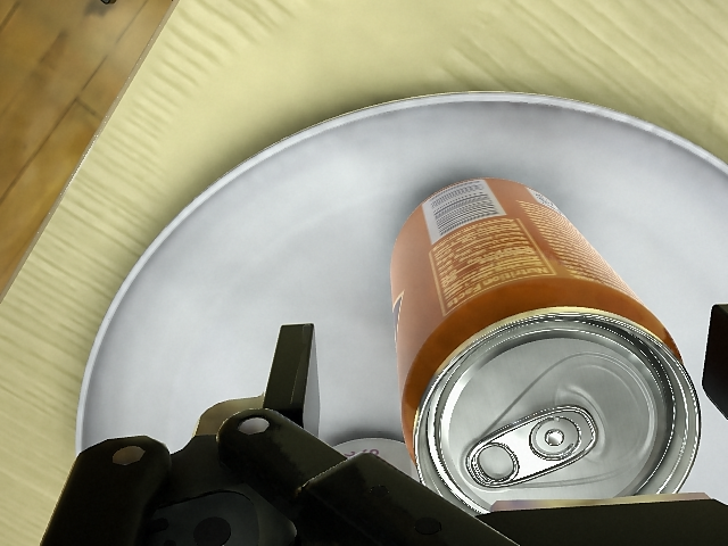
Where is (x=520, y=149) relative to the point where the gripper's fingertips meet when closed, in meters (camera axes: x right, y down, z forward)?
(0.016, -0.051, 0.051)

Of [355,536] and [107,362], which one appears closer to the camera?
[355,536]

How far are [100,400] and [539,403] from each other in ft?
0.539

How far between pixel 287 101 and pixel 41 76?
0.815 metres

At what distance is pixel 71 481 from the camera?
10.4 cm

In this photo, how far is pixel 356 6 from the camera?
216 millimetres

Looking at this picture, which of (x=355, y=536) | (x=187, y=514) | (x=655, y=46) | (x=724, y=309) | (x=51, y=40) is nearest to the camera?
(x=355, y=536)

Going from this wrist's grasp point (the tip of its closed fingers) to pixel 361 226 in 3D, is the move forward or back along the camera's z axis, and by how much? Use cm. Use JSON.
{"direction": "forward", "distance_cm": 6.2}

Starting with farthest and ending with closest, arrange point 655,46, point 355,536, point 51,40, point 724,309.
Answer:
point 51,40, point 655,46, point 724,309, point 355,536

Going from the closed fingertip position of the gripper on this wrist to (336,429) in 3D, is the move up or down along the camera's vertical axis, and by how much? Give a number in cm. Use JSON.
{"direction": "down", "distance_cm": 4.2}

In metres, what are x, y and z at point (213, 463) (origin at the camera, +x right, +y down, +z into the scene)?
(-0.024, 0.030, 0.115)

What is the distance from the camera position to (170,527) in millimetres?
109

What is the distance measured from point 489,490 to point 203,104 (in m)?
0.144

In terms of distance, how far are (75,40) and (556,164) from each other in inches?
32.82

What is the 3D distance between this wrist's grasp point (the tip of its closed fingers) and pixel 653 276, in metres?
0.093

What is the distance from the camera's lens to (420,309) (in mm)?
159

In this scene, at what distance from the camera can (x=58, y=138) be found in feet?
3.108

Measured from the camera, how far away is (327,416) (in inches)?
10.15

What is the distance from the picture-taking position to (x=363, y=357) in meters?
0.250

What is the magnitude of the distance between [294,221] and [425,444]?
0.108m

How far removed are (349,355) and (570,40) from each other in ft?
0.398

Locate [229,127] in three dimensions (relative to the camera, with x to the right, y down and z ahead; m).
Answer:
(-0.042, -0.045, 0.229)

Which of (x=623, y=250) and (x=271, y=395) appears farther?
(x=623, y=250)

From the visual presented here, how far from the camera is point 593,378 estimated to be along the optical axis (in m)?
0.138

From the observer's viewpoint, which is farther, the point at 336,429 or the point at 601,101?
the point at 336,429

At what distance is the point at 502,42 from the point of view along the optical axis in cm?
22.0

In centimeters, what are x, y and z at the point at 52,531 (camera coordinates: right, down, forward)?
(-4.0, 3.3, 9.4)
